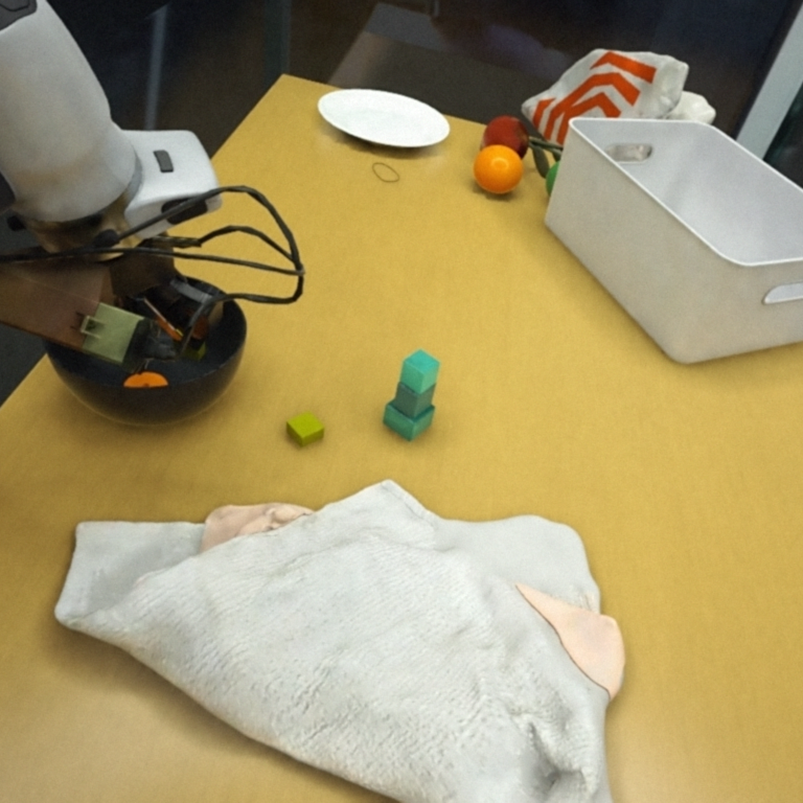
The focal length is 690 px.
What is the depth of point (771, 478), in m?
0.778
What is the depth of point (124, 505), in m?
0.572
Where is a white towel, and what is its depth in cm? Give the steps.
Position in the image: (428, 660)
Edges: (104, 641), (560, 641)
Span in the image = 560 - 104 = 456 px
Actual span: about 31.4 cm
Distance = focal length * actual span / span in the image = 690 * 31.4 / 456 = 47.5 cm
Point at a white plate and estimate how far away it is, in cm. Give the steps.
Position in the image: (402, 123)
Edges: (317, 106), (448, 132)
Span in the image = sqrt((448 - 317)^2 + (132 - 106)^2) = 134 px
Actual span: about 22.5 cm
Distance = focal length * actual span / span in the image = 690 * 22.5 / 134 = 115.9 cm
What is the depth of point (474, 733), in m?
0.459
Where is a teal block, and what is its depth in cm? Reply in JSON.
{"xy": [422, 366], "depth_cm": 64.7}
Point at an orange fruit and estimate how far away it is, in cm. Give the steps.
Position in the image: (490, 165)
Edges: (472, 169), (522, 169)
Span in the image = 522 - 472 = 50 px
Actual span: about 8.0 cm
Distance = focal length * actual span / span in the image = 690 * 8.0 / 50 = 110.4 cm
